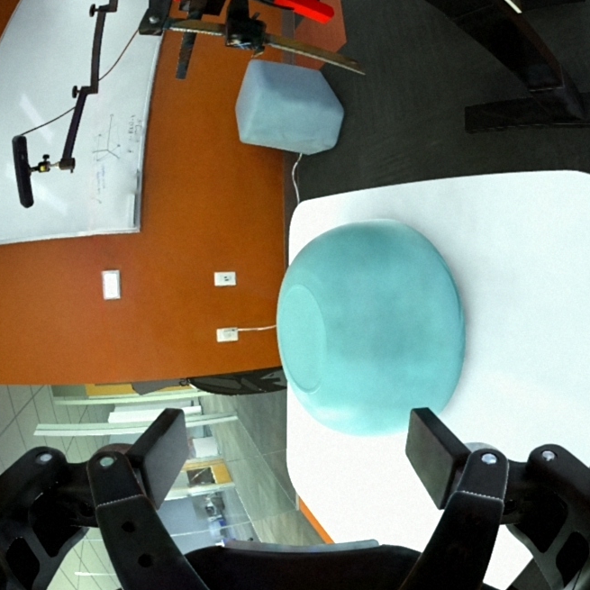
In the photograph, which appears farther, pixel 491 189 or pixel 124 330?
pixel 124 330

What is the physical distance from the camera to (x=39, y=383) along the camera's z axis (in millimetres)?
1227

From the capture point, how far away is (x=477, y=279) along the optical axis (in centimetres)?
15.2

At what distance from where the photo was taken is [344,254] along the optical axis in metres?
0.18

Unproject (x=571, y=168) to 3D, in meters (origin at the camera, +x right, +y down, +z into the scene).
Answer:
(0.638, -0.285, 0.457)

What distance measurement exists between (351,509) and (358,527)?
0.02 m

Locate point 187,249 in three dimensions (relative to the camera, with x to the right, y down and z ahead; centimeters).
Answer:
(-57.0, -23.8, 155.0)

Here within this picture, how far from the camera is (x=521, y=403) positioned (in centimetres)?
12.4

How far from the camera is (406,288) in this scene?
15.7 centimetres

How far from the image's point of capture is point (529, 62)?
26.5cm

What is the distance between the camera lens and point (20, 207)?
1.11 meters

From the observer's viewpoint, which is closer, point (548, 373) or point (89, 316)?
point (548, 373)

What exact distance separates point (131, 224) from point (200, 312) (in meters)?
0.60

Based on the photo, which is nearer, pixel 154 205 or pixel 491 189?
pixel 491 189

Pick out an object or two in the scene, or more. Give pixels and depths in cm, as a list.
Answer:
- teal bowl (391, 332): 15.3 cm
- blue pouf (315, 126): 125.7 cm

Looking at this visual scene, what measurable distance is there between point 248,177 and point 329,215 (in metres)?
1.51

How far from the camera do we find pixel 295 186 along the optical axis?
1.75 metres

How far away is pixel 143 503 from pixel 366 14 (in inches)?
66.45
